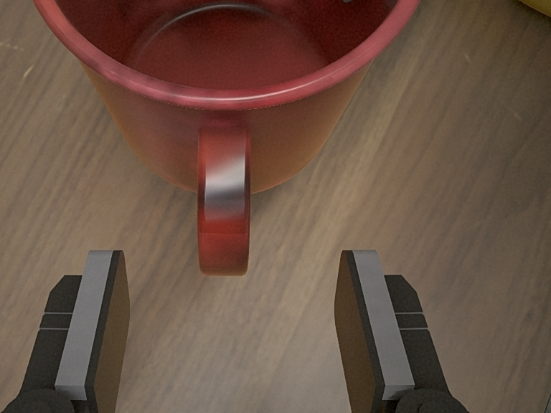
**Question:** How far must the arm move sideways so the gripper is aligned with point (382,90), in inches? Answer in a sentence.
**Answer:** Measured sideways from the fingers, the position of point (382,90) is 3 in right.

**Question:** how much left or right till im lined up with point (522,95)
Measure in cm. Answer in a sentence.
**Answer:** Measured left/right from the fingertips, point (522,95) sits 14 cm right.

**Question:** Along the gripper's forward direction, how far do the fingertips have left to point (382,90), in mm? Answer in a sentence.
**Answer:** The remaining forward travel before the fingers are even with point (382,90) is 192 mm.

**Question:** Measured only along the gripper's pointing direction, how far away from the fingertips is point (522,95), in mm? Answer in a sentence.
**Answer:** The approach-axis offset between the TCP and point (522,95) is 190 mm.

